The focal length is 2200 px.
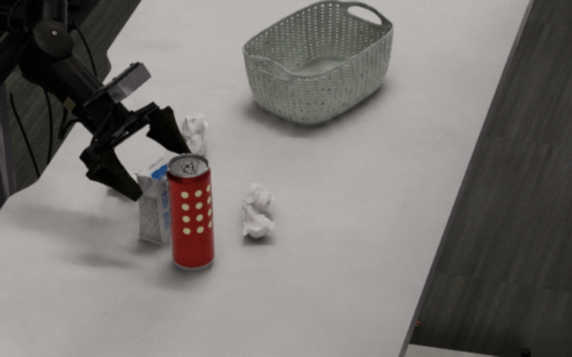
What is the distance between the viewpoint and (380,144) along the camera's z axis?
10.204 ft

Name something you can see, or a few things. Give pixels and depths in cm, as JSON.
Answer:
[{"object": "red drink can", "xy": [191, 174], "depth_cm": 278.9}, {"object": "green basket", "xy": [307, 93], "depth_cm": 310.7}, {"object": "white crumpled tissue", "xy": [255, 203], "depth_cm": 294.5}]

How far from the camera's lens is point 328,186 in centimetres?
302.2

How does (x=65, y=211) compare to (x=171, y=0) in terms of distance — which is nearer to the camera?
(x=65, y=211)

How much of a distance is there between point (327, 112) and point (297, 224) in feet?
0.850

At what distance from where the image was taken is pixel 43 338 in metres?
2.745

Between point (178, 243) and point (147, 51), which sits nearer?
point (178, 243)

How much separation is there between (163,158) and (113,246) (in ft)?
0.446

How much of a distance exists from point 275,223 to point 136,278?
216mm

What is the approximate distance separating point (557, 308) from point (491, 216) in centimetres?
32.1

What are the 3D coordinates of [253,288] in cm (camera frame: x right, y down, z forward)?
(-4.2, 14.2, 282.4)

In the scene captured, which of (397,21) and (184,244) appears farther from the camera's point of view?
(397,21)

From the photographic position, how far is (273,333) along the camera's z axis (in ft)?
8.998

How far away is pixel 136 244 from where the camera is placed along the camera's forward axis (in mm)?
2915

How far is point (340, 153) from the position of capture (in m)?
3.091

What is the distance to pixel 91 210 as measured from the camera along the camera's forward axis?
9.798ft

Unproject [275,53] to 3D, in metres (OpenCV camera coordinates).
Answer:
(-0.015, -0.184, 3.242)

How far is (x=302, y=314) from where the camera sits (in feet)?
9.102
